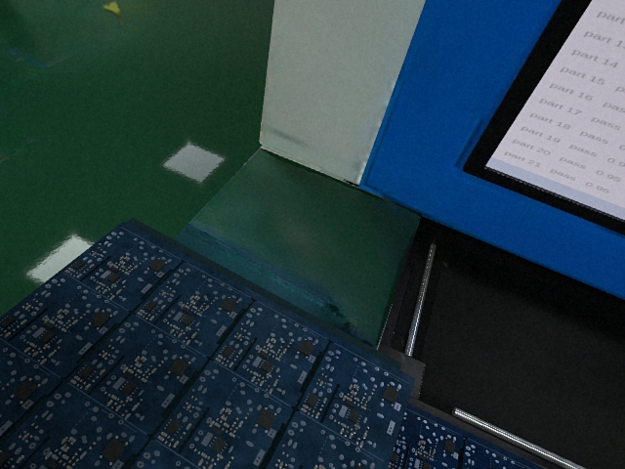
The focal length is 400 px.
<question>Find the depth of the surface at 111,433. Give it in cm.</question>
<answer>Estimated at 17.3 centimetres.</answer>
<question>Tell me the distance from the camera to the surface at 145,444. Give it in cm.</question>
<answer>About 18.0 centimetres.</answer>
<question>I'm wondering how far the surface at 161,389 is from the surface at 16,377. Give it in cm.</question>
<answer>Just about 6.4 centimetres.</answer>
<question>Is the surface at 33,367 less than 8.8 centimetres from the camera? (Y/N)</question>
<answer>N</answer>
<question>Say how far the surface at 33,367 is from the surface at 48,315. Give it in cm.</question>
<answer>It's about 2.8 centimetres.</answer>
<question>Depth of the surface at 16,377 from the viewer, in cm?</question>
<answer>About 18.1 centimetres.</answer>
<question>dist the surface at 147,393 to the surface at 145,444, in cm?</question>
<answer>About 2.1 centimetres, straight-line.</answer>
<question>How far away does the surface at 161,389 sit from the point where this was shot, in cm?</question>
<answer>Somewhere near 18.9 centimetres.</answer>
